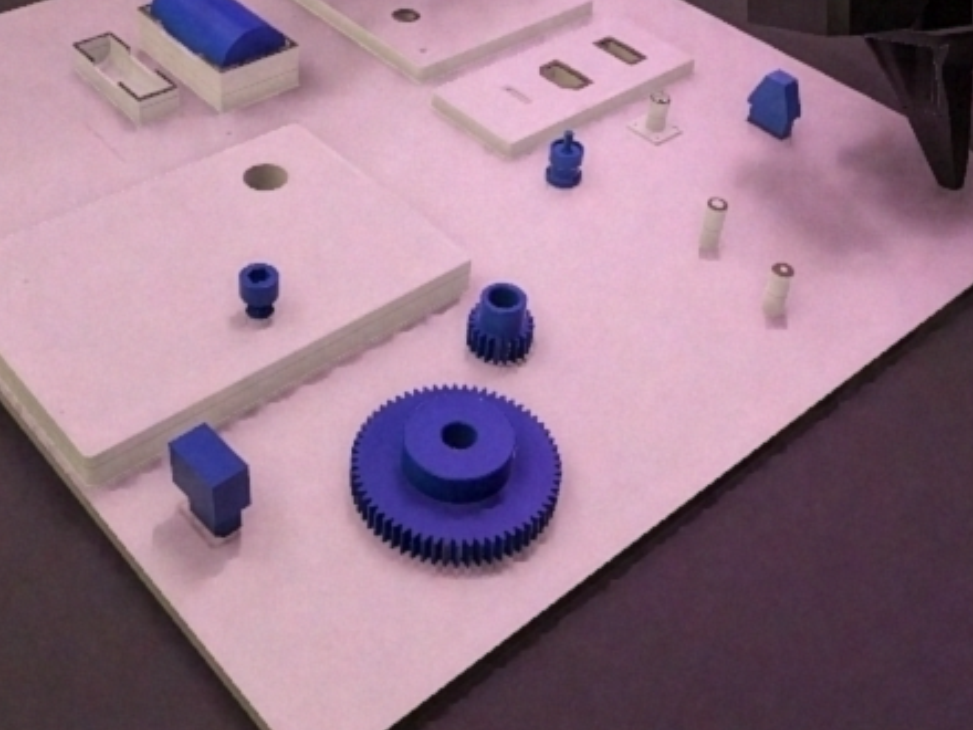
Question: Guess how far the small blue block at <775, 118> is from the lens. Answer in mm.
Answer: Approximately 543mm.

Question: Can you estimate how wide the large blue gear actually is (mm)?
Answer: Approximately 61mm.

Question: how wide would u say the small blue block at <775, 118> is
Answer in mm.
Answer: Approximately 22mm.

